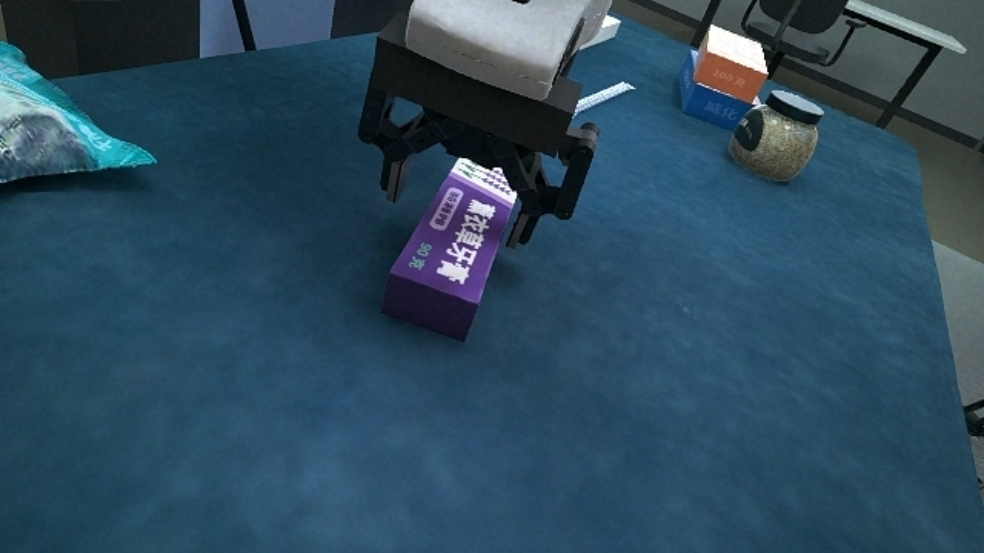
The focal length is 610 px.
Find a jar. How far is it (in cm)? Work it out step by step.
Position in the image: (767, 148)
Edges: (735, 128), (808, 159)
Size in the image = sqrt((808 - 735)^2 + (159 - 128)^2) = 79 px
True size: about 9.4 cm
Depth = focal length * true size / size in the image = 610 * 9.4 / 79 = 72.6 cm
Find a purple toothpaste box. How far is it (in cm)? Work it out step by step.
Position in the image: (434, 292)
Edges: (413, 231), (493, 259)
Size in the image = sqrt((493 - 413)^2 + (259 - 231)^2) = 85 px
True size: about 5.4 cm
Depth = focal length * true size / size in the image = 610 * 5.4 / 85 = 38.8 cm
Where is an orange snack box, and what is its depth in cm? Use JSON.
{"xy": [747, 71], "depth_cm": 83.8}
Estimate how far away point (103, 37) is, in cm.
63.7
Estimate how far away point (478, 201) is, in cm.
44.6
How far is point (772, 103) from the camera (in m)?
0.739
